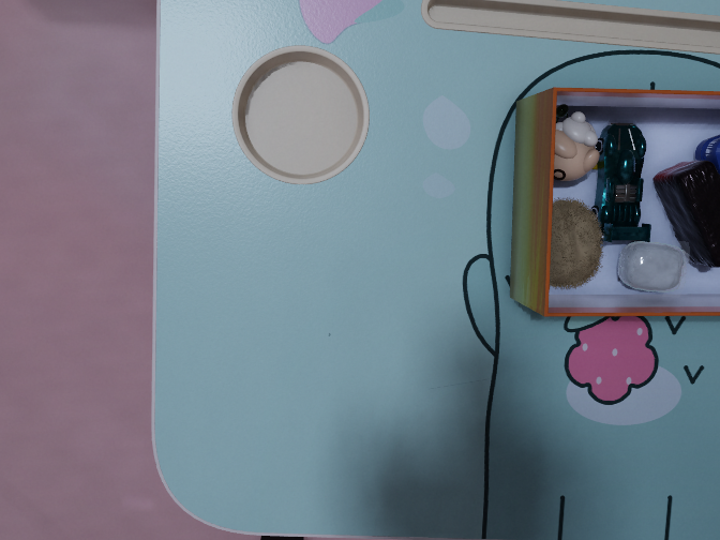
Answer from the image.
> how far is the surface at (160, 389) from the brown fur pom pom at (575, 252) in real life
The real-world distance between the brown fur pom pom at (575, 252) and the surface at (160, 389) is approximately 0.268 m.
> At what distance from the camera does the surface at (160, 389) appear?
The distance from the camera to the surface at (160, 389) is 0.455 m.
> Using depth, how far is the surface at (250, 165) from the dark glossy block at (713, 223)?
The distance of the surface at (250, 165) from the dark glossy block at (713, 223) is about 0.282 m.
